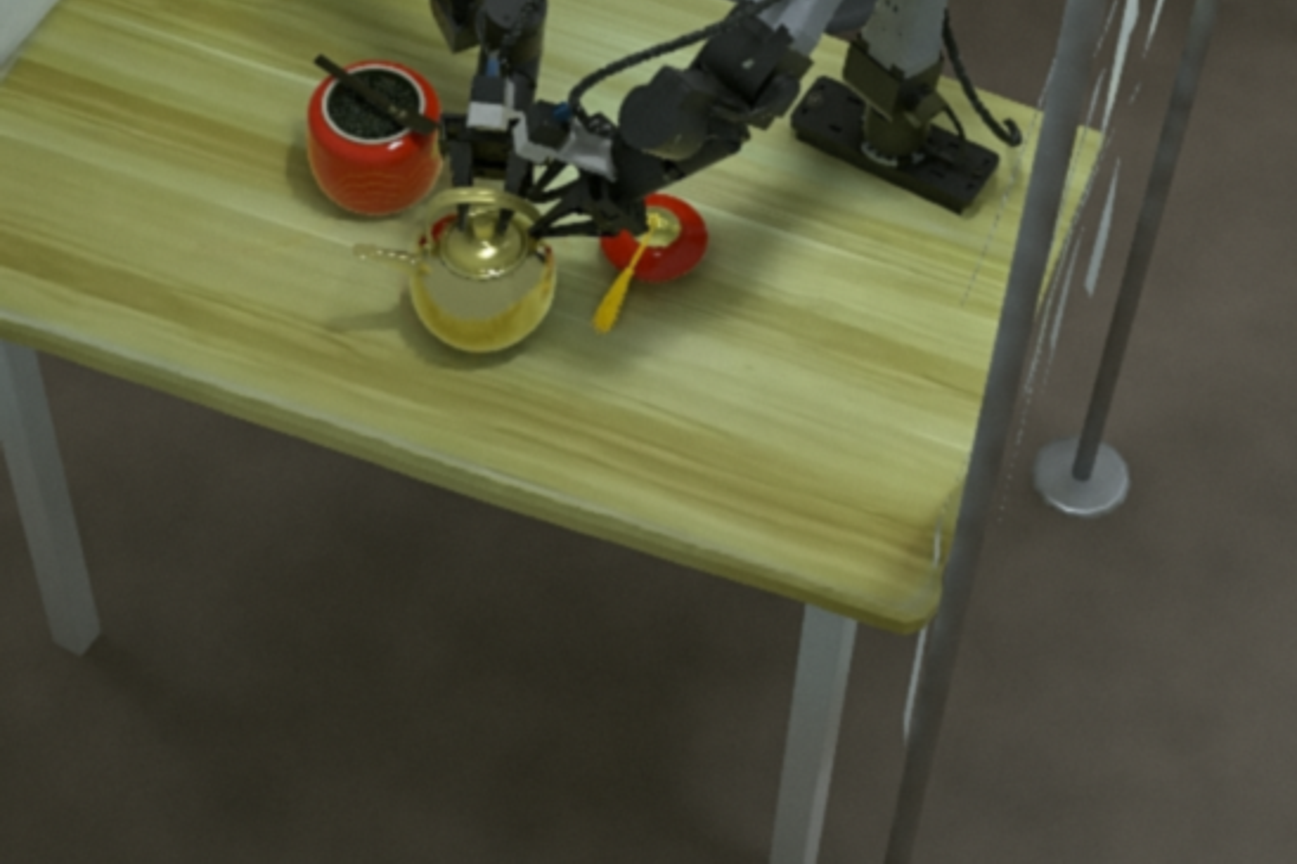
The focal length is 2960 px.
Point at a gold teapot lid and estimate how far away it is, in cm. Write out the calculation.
Pixel: (476, 242)
Edge pixels: (438, 244), (527, 244)
Apparent span = 527 − 438 = 89 px
True span ≈ 8.0 cm
Depth = focal length × true span / apparent span = 2960 × 8.0 / 89 = 266.1 cm
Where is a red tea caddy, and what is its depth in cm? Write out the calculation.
Pixel: (363, 164)
Edge pixels: (308, 126), (433, 189)
Apparent span = √((433 − 308)² + (189 − 126)²) = 140 px
True span ≈ 13.4 cm
Depth = focal length × true span / apparent span = 2960 × 13.4 / 140 = 283.3 cm
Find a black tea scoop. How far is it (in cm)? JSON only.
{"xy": [420, 124], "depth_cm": 272.7}
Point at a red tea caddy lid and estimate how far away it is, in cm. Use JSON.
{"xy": [652, 254], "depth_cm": 274.8}
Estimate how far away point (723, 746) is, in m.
3.31
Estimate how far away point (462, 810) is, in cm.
324.3
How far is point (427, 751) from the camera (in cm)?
328.3
